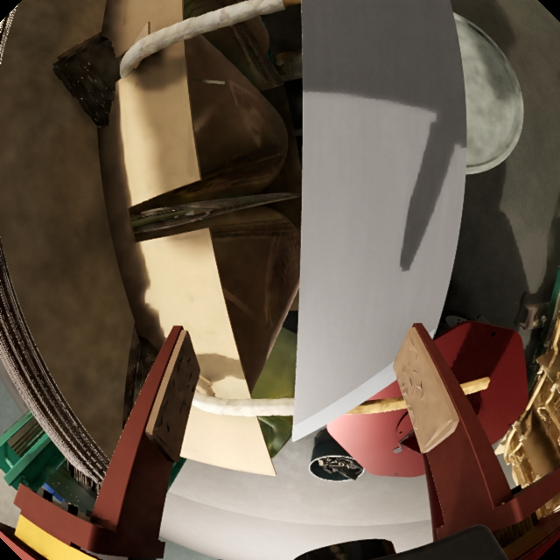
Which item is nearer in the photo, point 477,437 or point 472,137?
point 477,437

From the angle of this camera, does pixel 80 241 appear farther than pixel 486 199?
No

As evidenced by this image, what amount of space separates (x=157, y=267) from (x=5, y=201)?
0.374ft

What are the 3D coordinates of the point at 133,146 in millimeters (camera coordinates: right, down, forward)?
(-101, -92, 145)

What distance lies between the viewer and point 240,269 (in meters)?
0.260

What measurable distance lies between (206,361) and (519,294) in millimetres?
932

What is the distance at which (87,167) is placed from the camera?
13.7cm

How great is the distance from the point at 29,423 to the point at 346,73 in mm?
901

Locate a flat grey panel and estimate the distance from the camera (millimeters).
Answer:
(364, 201), 98 millimeters

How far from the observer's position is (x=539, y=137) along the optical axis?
16.79 inches

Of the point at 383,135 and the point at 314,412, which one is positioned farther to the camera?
the point at 314,412

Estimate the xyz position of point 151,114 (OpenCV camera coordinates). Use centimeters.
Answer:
(-8.5, -11.0, 13.5)

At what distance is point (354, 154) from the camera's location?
0.091 metres

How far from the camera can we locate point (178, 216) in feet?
1.889

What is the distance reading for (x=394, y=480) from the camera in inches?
40.00

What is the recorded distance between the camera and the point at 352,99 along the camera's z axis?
82mm

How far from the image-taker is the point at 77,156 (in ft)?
0.416

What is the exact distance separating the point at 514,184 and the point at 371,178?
80.3 centimetres
